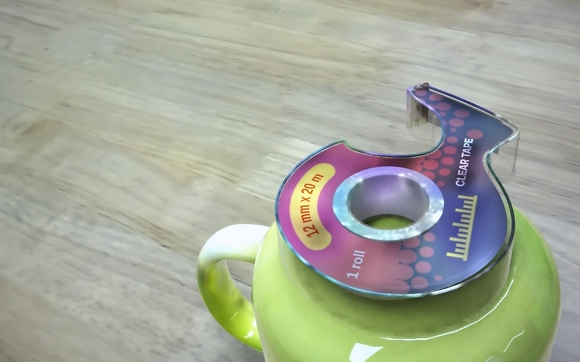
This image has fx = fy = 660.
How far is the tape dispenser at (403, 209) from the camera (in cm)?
17.1
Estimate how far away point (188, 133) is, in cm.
38.8
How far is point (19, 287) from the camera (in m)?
0.31
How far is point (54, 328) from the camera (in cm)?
28.6
